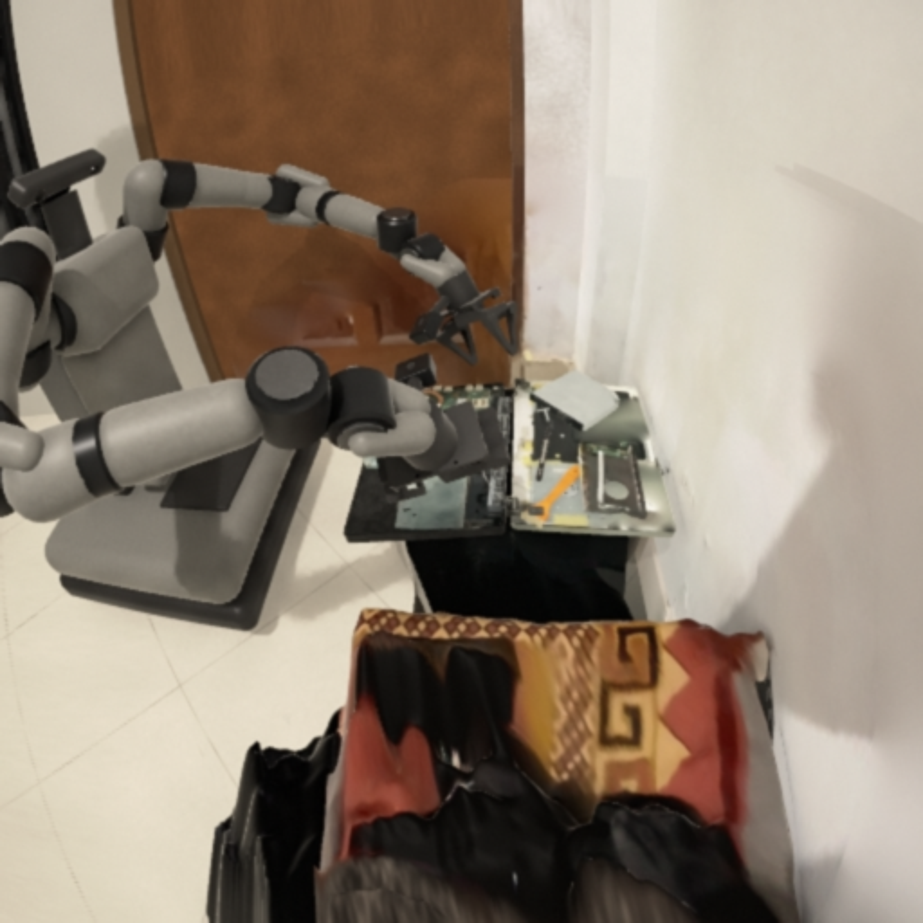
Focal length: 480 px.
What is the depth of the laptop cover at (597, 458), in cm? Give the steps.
Real size: about 23.8 cm
Edges: (514, 453), (659, 463)
Apparent size = sqrt((659 - 514)^2 + (463 - 453)^2) = 145 px
Depth = focal length * real size / apparent size = 480 * 23.8 / 145 = 78.8 cm
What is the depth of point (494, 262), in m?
1.024
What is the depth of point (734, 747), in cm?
32.6
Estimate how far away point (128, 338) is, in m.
0.597
